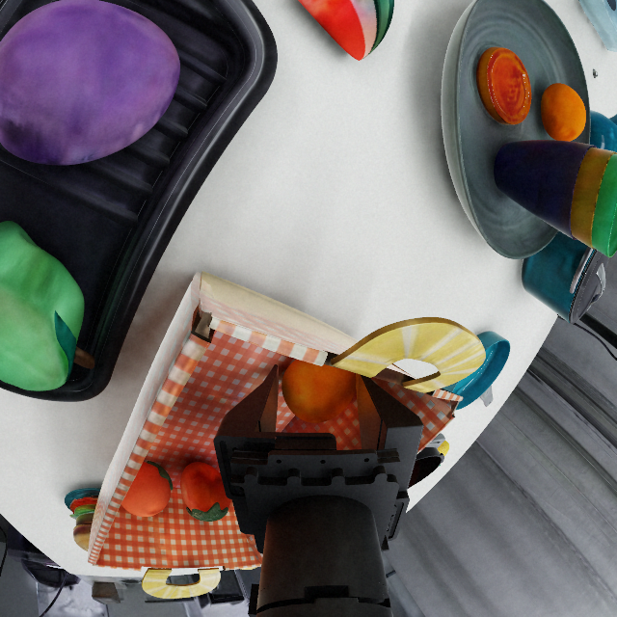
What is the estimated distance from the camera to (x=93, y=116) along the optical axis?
0.078 metres

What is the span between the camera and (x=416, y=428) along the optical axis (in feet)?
0.469

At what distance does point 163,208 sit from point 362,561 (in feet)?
0.561

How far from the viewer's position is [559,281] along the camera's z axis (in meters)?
0.251

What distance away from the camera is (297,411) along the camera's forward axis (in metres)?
0.202

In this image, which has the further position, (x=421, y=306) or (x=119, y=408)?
(x=421, y=306)

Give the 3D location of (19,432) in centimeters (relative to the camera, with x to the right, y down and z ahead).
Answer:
(-25.1, 10.8, 16.5)

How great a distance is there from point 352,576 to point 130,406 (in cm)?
19.4

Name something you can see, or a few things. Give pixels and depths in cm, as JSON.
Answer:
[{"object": "red orange disc", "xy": [496, 80], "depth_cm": 15.5}, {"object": "purple plush vegetable", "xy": [52, 85], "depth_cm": 5.4}, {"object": "red fruit", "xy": [207, 506], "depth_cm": 20.1}, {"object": "dark navy cup", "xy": [535, 181], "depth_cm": 16.6}, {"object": "small orange fruit toy", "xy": [555, 100], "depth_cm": 16.7}]

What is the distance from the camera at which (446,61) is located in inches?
5.18

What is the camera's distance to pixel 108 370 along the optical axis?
147 mm

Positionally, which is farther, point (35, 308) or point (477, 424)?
point (477, 424)

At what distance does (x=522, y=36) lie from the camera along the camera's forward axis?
5.78 inches

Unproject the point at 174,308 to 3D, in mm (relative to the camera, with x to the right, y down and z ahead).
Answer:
(-83, 0, 177)

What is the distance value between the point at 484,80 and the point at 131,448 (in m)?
0.302

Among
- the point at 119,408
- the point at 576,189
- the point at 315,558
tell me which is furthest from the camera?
the point at 119,408

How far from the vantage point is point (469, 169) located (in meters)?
0.200

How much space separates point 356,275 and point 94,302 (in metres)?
0.176
